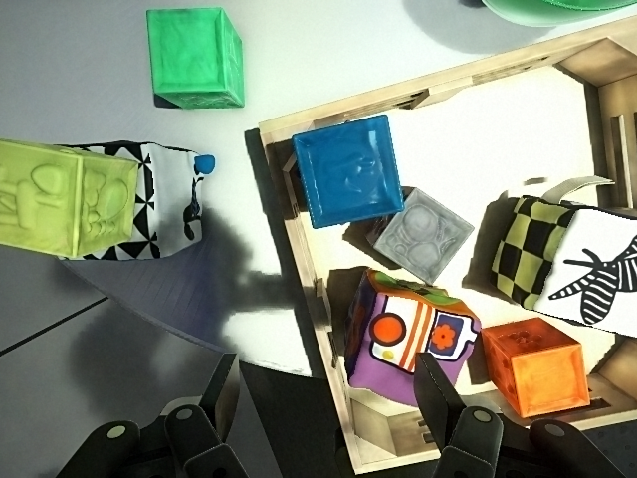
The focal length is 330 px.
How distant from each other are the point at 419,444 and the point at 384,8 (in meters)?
0.368

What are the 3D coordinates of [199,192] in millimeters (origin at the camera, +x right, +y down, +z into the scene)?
(-105, -41, 289)

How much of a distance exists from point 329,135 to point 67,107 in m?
0.257

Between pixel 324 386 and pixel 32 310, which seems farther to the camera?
pixel 324 386

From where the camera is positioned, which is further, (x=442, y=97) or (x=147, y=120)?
(x=147, y=120)

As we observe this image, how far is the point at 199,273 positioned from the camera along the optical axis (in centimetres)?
31.1

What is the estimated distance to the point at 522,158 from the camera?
0.285 m

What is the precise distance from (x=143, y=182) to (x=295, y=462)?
1.729 meters

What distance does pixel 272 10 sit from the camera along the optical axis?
10.69 inches

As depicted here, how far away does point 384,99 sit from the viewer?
23.2 cm

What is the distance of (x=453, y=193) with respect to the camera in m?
0.291

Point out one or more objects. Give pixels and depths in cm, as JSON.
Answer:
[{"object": "light green block", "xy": [80, 188], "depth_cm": 16.5}, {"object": "blue block", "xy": [350, 164], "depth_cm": 18.6}, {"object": "grey block", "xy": [412, 242], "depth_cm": 24.6}, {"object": "patterned cube", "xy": [169, 223], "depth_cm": 23.7}]

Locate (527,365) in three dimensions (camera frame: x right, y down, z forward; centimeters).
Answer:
(16.4, 10.0, 26.3)

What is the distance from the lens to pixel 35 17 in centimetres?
27.5

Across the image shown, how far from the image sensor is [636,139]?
0.254 m

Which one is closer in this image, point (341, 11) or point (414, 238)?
point (414, 238)

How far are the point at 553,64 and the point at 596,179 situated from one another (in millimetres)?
104

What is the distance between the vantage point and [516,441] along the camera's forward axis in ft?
0.331
